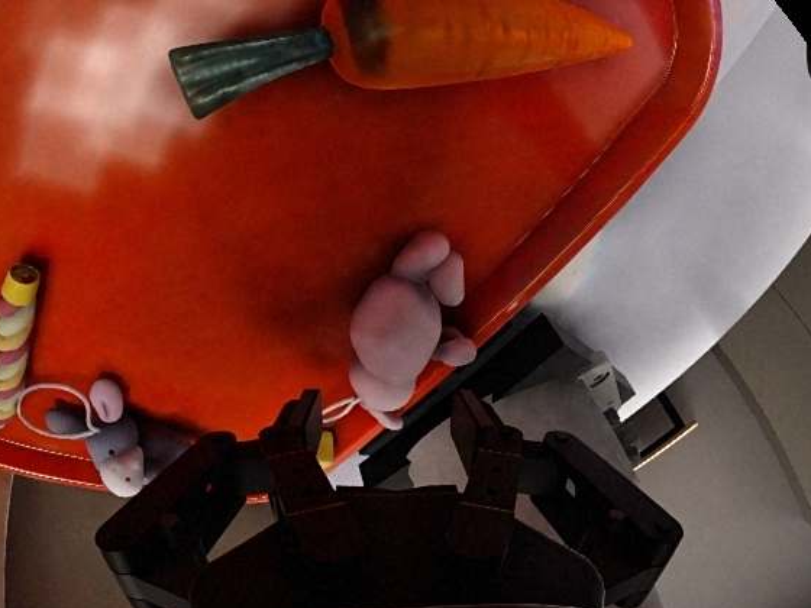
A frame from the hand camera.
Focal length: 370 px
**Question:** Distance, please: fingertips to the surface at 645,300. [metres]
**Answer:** 0.239

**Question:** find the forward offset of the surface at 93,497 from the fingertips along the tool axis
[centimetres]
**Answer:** 4.5

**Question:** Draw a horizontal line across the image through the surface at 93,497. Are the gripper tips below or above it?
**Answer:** above

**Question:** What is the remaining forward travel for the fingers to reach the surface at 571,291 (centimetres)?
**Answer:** 6.4

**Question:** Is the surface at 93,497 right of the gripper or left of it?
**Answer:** left

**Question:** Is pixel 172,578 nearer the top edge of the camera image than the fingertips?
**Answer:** no

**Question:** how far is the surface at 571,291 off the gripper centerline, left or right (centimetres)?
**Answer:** 11.6 to the right

